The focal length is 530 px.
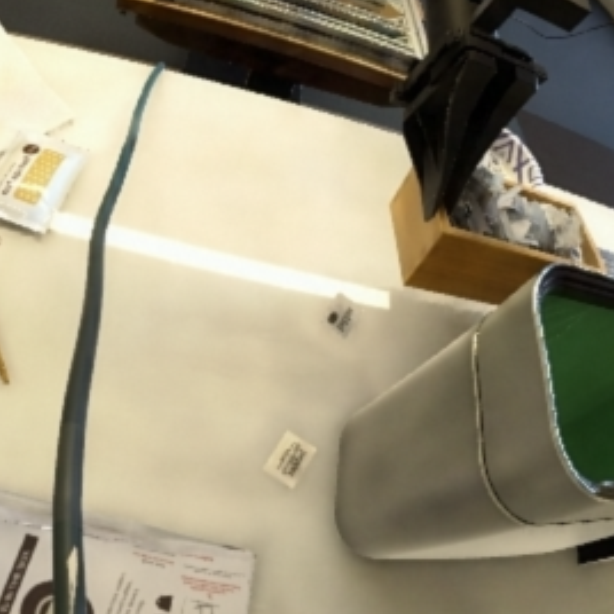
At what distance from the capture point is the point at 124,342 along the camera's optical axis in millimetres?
376

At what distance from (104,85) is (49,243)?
0.207m

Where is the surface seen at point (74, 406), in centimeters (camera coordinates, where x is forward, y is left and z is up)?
(15.2, 7.0, -3.3)

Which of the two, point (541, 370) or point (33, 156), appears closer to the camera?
point (541, 370)

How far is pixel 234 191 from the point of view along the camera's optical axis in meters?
0.483

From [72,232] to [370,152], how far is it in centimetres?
33.9

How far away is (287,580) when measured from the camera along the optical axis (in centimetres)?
34.0

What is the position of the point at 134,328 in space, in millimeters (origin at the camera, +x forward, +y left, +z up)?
(384, 127, -19)

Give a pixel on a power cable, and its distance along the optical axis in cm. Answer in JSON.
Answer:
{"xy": [81, 376], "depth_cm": 16.3}

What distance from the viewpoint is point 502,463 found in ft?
0.748

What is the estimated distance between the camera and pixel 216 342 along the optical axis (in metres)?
0.405

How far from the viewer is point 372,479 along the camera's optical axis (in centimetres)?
33.6

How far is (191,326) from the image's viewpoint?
1.322 feet

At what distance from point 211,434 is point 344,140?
0.359 m

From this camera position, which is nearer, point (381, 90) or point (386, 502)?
point (386, 502)

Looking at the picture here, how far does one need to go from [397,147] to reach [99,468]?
469mm

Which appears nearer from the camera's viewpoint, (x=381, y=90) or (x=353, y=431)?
(x=353, y=431)

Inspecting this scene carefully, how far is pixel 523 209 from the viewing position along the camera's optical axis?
0.401 metres

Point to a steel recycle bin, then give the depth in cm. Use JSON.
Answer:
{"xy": [512, 402], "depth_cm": 23.2}
